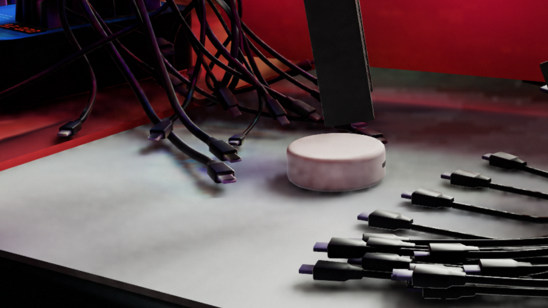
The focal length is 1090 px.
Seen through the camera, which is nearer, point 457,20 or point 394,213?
point 394,213

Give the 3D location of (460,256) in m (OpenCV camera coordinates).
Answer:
(0.071, 0.039, 0.412)

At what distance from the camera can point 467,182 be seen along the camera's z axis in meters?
0.522

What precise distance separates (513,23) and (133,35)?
9.36 inches

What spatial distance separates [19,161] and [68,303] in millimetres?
170

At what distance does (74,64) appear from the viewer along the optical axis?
695 mm

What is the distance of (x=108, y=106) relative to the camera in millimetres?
689

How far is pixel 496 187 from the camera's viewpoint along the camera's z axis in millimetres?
517

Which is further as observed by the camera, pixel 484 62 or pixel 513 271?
pixel 484 62

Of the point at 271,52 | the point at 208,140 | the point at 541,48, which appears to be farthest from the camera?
the point at 271,52

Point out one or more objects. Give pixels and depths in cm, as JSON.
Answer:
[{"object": "cable plug", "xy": [466, 179], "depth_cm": 52.2}, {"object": "black cord", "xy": [544, 197], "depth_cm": 50.3}, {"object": "white disc", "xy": [311, 168], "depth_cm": 52.4}, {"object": "blue charging hub", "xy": [35, 63], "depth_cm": 67.3}]

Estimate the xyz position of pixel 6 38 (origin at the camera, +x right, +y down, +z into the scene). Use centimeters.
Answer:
(-16.3, -7.0, 66.3)

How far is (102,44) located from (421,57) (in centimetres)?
19.8

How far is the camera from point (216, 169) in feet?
1.757

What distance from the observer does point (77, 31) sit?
2.269 feet

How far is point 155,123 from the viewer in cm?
63.3

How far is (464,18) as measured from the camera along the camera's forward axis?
65.3 cm

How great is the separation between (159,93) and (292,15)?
0.101 metres
